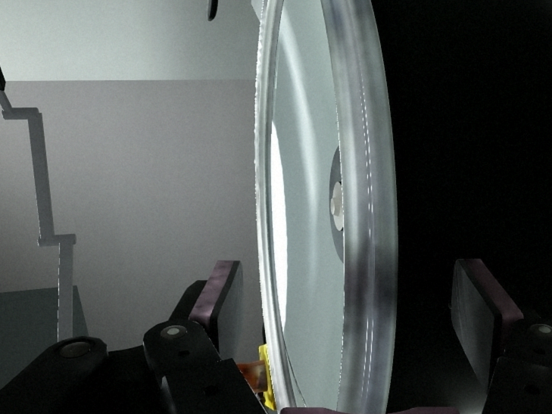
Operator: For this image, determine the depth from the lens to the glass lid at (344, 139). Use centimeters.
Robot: 13.7 cm
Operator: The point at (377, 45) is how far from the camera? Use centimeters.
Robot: 14.0 cm
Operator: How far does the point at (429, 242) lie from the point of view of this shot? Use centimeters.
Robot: 15.4 cm
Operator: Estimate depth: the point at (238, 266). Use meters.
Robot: 0.145 m
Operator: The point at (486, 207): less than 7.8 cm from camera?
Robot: no
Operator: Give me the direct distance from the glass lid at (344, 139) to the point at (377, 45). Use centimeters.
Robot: 2.8 cm
